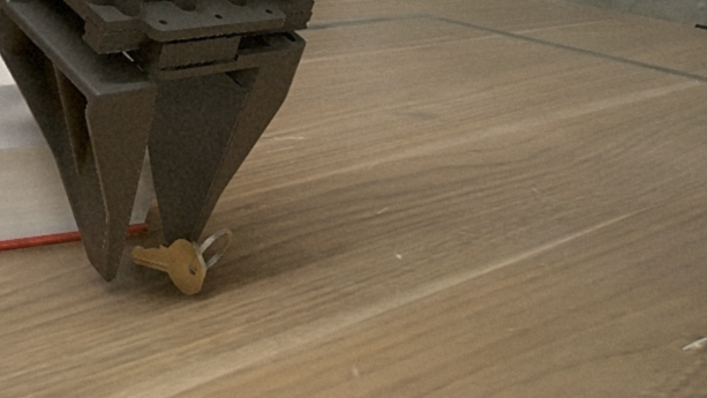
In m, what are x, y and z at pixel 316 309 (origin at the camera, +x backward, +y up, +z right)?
(-0.323, -0.036, -0.012)

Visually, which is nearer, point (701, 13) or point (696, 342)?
point (696, 342)

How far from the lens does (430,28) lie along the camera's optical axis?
828 millimetres

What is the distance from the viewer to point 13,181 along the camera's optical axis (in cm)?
33.7

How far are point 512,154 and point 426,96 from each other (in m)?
0.111

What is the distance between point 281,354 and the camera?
0.293 meters

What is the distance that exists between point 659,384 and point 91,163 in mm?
184

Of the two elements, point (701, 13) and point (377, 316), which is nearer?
point (377, 316)

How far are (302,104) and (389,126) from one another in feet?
0.188

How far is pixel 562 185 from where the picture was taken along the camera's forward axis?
46.9 centimetres

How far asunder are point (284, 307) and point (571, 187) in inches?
7.70

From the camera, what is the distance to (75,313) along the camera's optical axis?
0.992 feet

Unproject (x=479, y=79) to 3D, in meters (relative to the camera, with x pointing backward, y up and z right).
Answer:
(-0.664, 0.081, 0.084)

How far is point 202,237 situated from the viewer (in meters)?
0.369

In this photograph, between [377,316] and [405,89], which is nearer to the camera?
[377,316]

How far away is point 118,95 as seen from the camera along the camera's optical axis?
261 millimetres

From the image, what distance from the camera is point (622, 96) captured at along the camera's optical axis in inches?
25.69
